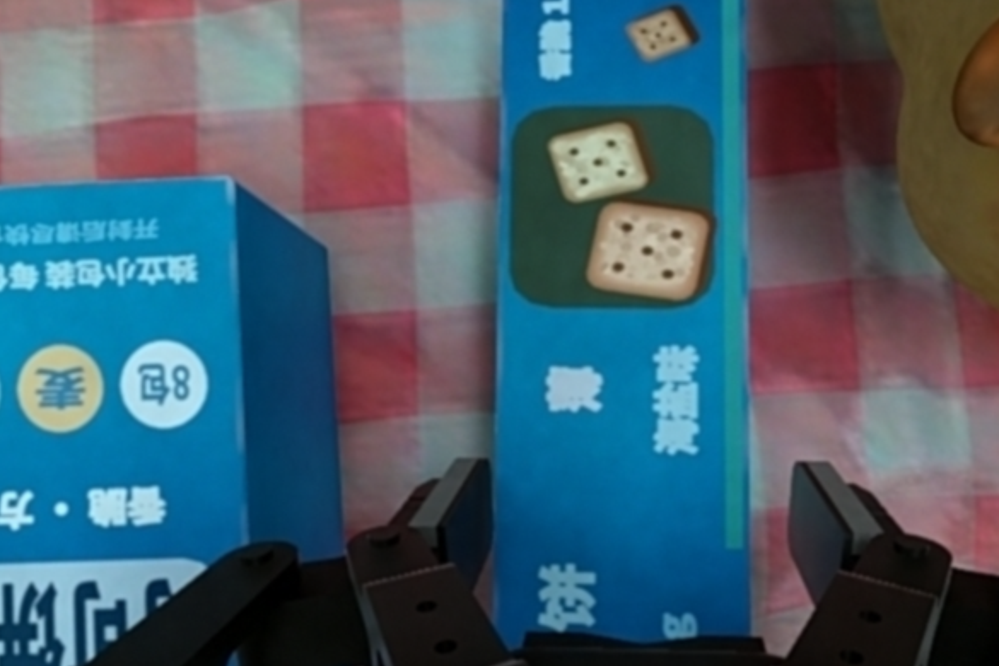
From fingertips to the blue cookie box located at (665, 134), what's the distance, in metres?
0.079 m
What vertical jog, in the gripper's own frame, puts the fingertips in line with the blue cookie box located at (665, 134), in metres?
up 0.077 m
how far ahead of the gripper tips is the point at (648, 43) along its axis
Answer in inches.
0.8 in
